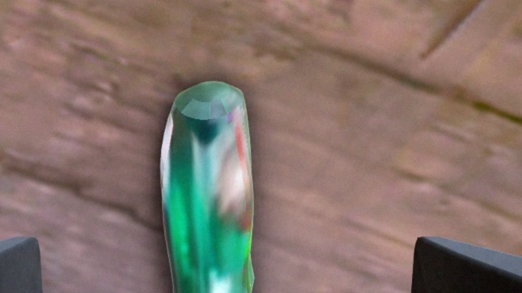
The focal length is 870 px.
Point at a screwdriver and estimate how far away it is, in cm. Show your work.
Pixel: (215, 111)
Edge pixels: (164, 231), (252, 226)
Span in the image = sqrt((252 - 164)^2 + (231 - 226)^2) = 88 px
Real span: about 1.9 cm
Distance from the camera = focal length * real span / span in the image = 870 * 1.9 / 88 = 18.8 cm
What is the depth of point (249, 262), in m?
0.193
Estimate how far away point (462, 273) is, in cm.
7.5
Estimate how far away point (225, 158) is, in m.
0.179
